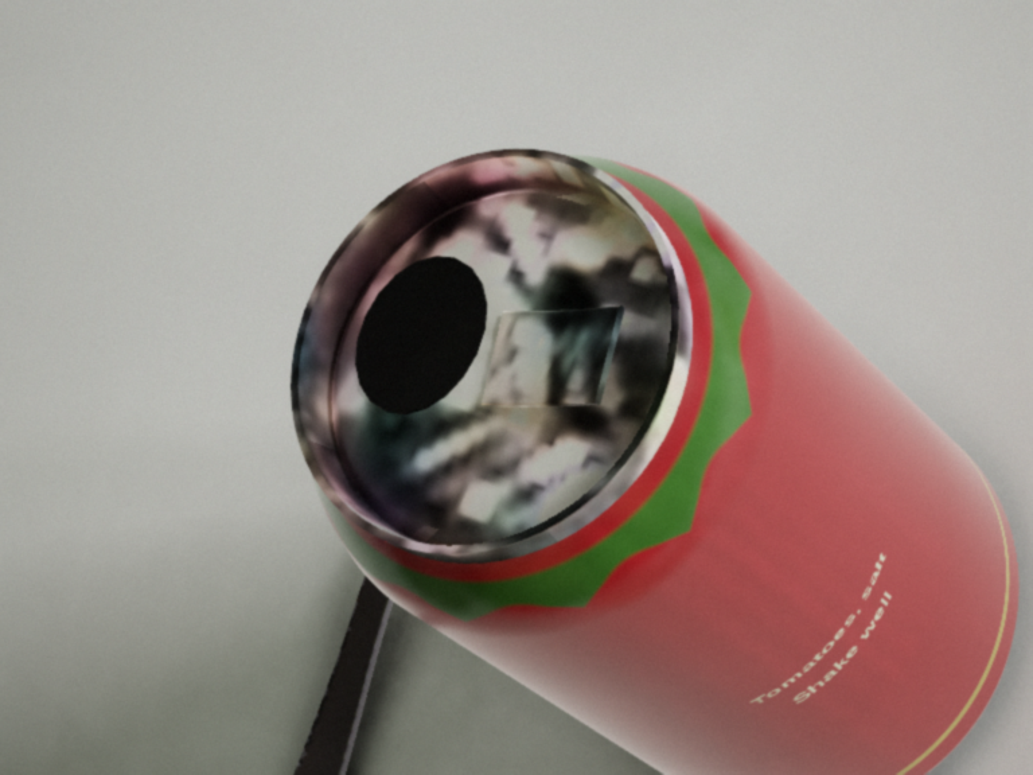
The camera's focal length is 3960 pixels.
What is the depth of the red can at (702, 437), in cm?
52.6
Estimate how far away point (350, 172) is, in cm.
67.2
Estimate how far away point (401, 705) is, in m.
0.632
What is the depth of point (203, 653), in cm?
65.2
